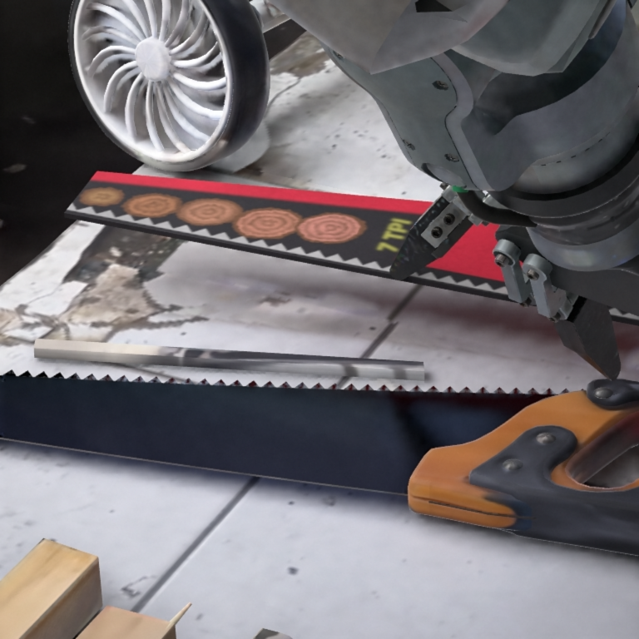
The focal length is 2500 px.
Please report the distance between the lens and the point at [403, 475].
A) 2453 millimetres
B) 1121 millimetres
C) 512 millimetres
B) 1121 millimetres
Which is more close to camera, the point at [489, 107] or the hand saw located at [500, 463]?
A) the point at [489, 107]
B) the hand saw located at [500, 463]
A) the point at [489, 107]
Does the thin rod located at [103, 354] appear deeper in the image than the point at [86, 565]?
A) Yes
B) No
A) Yes
